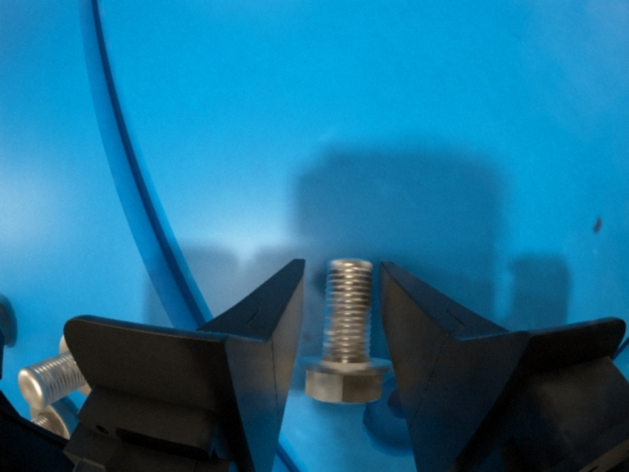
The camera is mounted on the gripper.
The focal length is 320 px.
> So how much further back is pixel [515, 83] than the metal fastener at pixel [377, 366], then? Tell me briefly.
It's 34mm deeper.
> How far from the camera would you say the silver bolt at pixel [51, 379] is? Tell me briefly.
Estimated at 76mm.
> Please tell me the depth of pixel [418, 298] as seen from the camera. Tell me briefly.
Roughly 76mm from the viewpoint.
